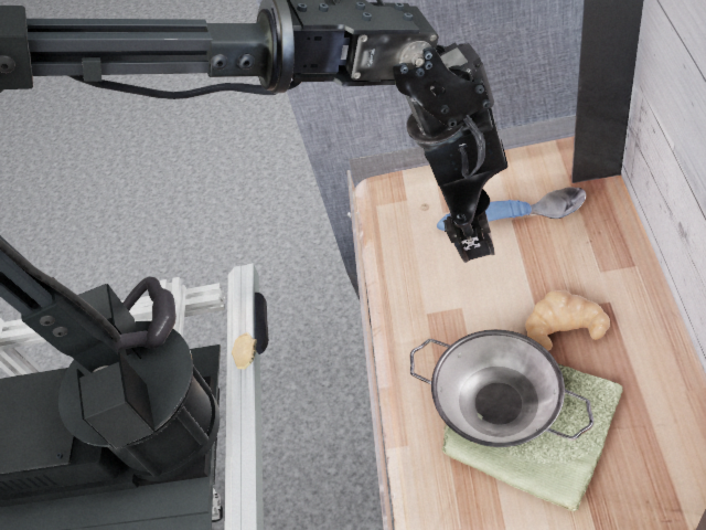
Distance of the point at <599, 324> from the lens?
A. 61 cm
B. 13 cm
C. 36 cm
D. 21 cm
A
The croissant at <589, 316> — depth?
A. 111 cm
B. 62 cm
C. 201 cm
B
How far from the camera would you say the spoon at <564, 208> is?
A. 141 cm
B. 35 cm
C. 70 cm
C
